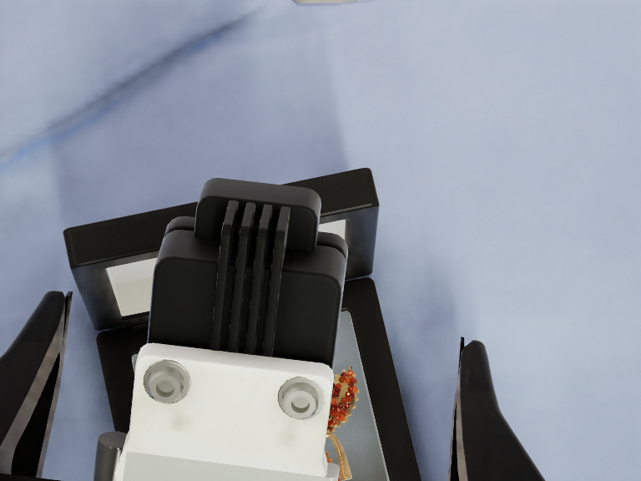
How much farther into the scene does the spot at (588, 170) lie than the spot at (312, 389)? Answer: 7.2 in
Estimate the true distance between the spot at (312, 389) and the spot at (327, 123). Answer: 7.6 in
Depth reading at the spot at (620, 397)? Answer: 24.8 in
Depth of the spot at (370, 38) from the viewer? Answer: 25.7 in
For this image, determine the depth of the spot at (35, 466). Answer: 22.6 in
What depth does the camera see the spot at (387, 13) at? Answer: 25.8 in
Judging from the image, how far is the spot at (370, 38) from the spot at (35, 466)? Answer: 6.0 in
